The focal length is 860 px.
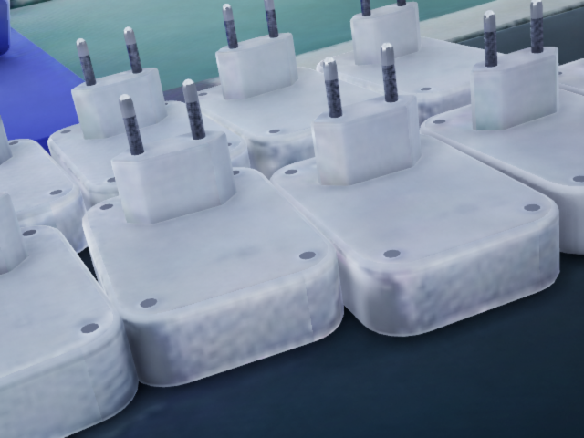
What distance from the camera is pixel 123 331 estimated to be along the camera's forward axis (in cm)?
20.6

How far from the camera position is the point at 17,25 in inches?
28.69

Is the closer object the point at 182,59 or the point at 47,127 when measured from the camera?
the point at 47,127

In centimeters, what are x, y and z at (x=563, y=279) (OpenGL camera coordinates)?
(7.4, -1.6, -23.3)

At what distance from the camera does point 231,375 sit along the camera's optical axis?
0.704ft

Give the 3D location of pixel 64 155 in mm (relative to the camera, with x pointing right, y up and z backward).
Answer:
(-85, 24, -321)

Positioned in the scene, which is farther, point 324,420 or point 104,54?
point 104,54

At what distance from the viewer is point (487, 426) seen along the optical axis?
184 mm

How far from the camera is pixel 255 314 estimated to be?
0.212 meters

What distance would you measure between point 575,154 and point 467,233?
0.057 m

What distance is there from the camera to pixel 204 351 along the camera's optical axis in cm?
21.1

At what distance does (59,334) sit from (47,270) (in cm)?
3.6

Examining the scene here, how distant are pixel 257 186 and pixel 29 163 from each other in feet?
0.330

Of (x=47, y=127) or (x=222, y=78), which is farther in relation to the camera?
(x=47, y=127)

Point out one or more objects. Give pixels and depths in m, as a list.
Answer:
- white adapter (190, 248): 0.234 m

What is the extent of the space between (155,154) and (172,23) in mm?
419

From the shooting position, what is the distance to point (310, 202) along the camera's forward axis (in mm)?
251

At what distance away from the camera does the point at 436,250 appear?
0.214 meters
